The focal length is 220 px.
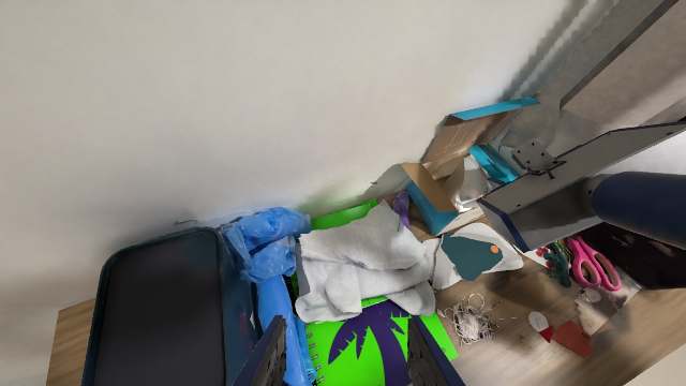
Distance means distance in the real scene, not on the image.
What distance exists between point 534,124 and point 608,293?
325 millimetres

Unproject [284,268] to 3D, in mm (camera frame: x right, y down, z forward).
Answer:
(-80, 104, 307)

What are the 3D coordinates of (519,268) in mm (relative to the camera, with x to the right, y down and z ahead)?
(326, 140, 414)

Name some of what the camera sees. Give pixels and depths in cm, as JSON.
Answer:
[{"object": "pink scissors", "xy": [594, 268], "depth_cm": 40.4}, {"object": "crumpled blue plastic bag", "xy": [259, 243], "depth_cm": 33.3}]

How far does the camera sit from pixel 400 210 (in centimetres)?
44.8

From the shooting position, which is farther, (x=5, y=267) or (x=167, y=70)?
(x=5, y=267)

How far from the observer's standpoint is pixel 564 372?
34.3cm

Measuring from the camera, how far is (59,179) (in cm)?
18.5

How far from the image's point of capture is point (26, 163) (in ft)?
0.541

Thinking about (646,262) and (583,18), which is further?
(646,262)

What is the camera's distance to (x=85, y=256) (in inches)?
11.13

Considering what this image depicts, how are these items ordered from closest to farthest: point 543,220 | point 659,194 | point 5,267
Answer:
1. point 659,194
2. point 543,220
3. point 5,267

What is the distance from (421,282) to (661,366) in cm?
150.7

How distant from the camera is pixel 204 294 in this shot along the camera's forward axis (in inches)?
10.10

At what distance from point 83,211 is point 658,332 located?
0.821 m

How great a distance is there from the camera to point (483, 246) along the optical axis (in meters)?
0.418

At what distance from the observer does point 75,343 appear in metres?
0.347

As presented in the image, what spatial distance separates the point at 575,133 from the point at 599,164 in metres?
0.165
